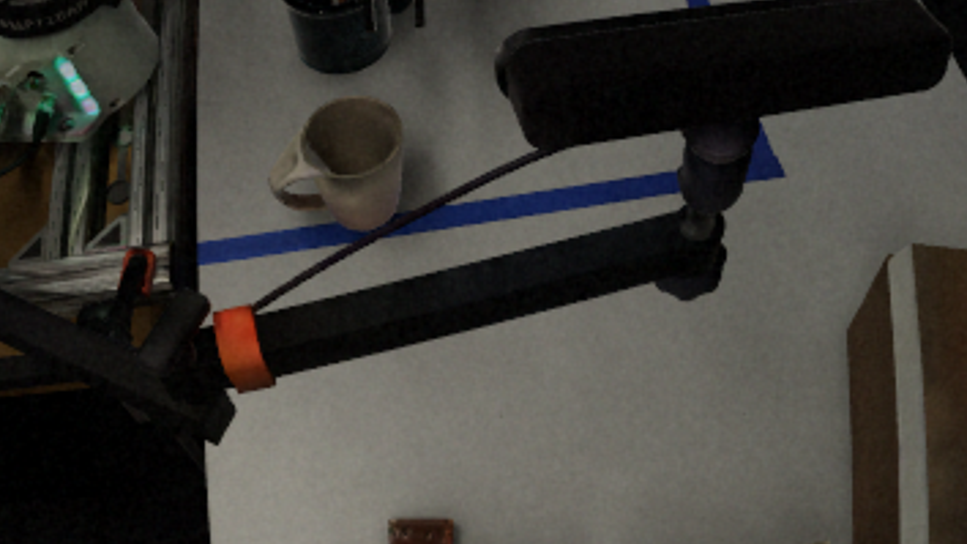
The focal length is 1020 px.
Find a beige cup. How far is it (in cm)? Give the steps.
Position in the image: (364, 143)
Edges: (326, 209), (366, 95)
Size in pixels = √((366 - 326)² + (209 - 95)²) = 121 px
Actual size ≈ 9.9 cm
Depth = focal length × actual size / size in pixels = 1020 × 9.9 / 121 = 83.5 cm
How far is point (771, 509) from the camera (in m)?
0.711
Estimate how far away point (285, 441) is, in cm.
76.5
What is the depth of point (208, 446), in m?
0.764
